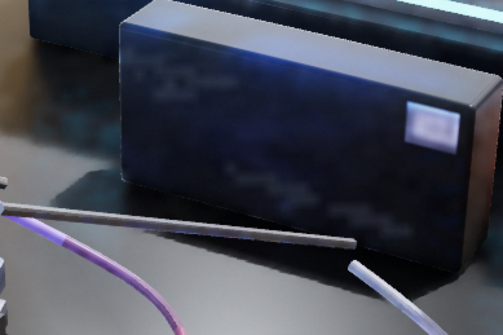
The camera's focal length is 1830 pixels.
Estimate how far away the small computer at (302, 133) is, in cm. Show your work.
Physical size ~ 21.6 cm
Endpoints: (120, 90), (493, 178)
Size in pixels = sqrt((493 - 120)**2 + (178 - 90)**2) = 383 px
Depth = focal length * physical size / size in pixels = 1830 * 21.6 / 383 = 103.2 cm
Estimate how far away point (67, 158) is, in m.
1.098
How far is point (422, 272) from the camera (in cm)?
98.9
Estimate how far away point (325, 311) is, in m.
0.956
